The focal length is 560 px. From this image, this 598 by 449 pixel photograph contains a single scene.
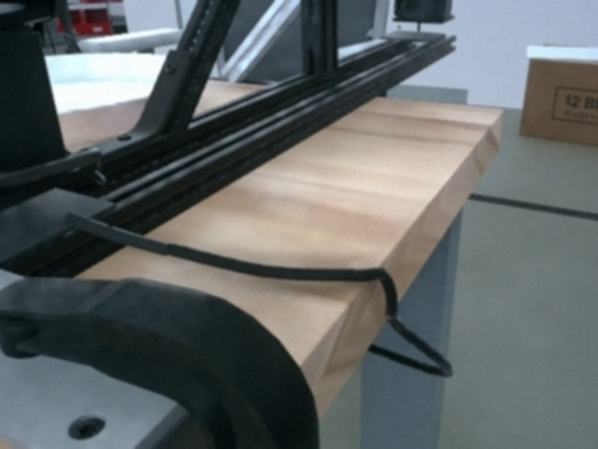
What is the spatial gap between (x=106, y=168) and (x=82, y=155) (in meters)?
0.10

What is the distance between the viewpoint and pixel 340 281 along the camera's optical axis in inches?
9.03

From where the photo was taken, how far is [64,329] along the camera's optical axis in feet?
0.49

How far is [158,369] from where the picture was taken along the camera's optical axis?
13.5 centimetres

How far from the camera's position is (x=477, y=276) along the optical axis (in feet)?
5.86

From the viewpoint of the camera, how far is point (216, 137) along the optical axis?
1.331 feet

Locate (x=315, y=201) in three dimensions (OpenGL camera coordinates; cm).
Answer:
(1.0, 1.3, -31.2)

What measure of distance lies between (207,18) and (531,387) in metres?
1.26

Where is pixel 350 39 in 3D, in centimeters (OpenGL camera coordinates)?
(12.9, 45.9, -137.2)

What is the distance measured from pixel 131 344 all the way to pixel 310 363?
0.08 m

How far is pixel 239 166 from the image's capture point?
0.35 metres

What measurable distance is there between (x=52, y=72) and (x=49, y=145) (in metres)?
0.43

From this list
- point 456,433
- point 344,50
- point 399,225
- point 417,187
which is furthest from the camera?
point 456,433

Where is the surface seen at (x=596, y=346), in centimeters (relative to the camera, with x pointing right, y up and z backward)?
(79.5, -32.5, -145.3)

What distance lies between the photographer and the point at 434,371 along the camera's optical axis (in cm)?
33.1

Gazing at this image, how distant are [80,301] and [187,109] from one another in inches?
9.91

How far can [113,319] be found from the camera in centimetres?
12.8

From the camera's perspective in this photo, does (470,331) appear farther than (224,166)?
Yes

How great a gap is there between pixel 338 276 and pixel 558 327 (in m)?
1.51

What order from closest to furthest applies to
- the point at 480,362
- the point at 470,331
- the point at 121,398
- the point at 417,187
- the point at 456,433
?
the point at 121,398
the point at 417,187
the point at 456,433
the point at 480,362
the point at 470,331

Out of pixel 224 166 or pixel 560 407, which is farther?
pixel 560 407

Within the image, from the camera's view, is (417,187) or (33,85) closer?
(33,85)

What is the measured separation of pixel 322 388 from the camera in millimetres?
211
